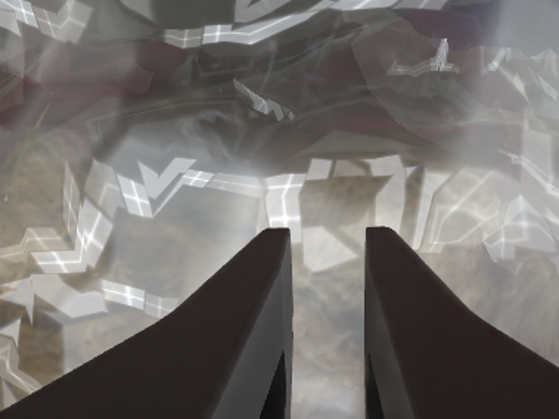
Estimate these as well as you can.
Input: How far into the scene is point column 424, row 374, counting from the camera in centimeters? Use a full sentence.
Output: Point column 424, row 374 has a depth from the camera of 7.0 cm.
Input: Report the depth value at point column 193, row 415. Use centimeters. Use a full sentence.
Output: Point column 193, row 415 sits 6.4 cm from the camera.
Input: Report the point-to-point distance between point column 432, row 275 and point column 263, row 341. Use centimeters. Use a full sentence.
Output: Point column 263, row 341 lies at a distance from point column 432, row 275 of about 1.7 cm.
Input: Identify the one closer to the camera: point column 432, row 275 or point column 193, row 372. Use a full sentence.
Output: Of point column 432, row 275 and point column 193, row 372, the camera is closer to point column 193, row 372.
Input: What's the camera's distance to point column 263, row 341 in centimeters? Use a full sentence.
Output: In this image, the depth of point column 263, row 341 is roughly 8.8 cm.
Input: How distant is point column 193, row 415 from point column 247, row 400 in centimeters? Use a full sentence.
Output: The straight-line distance between point column 247, row 400 and point column 193, row 415 is 1.6 cm.
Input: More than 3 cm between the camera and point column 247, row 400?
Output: yes
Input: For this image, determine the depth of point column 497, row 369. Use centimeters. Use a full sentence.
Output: From the look of it, point column 497, row 369 is 7.0 cm from the camera.
